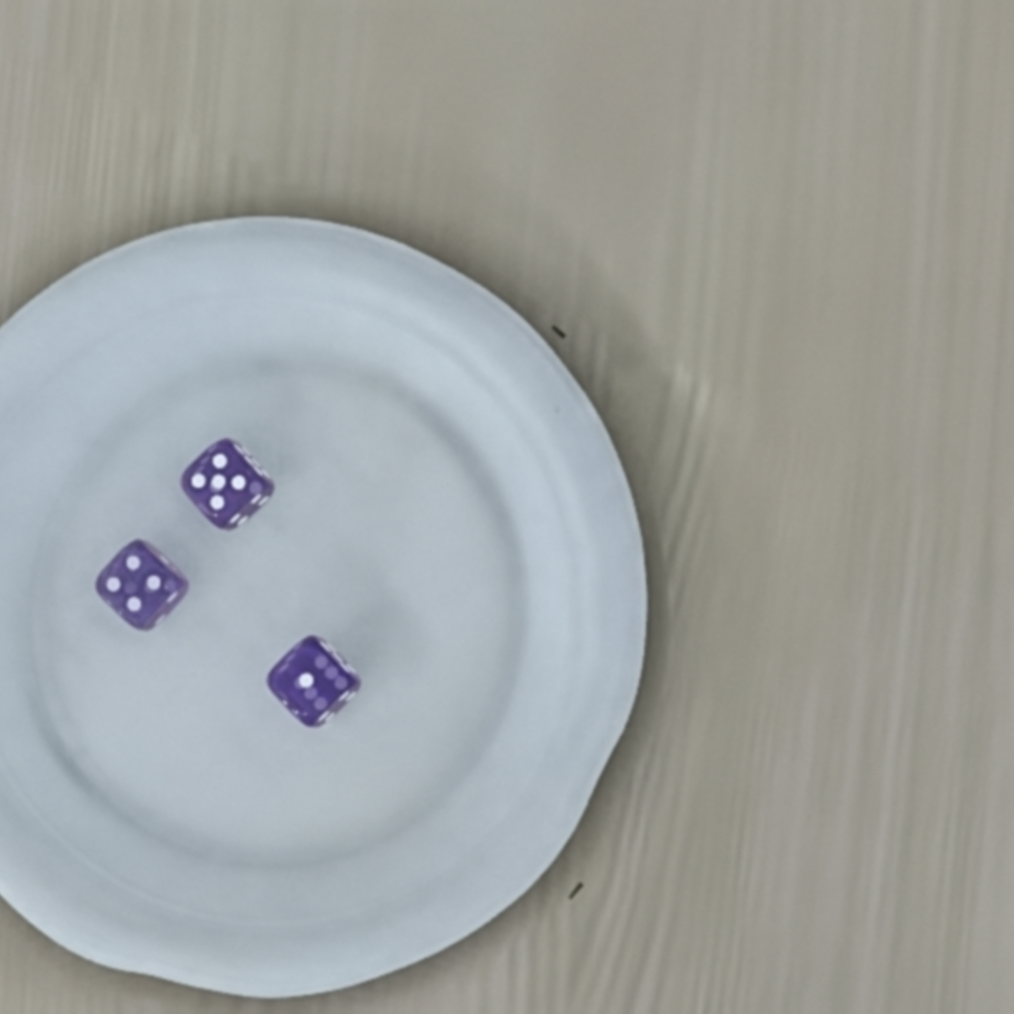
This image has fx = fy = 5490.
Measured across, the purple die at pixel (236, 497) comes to 1.7 centimeters.
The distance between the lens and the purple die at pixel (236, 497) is 111.1 centimeters.
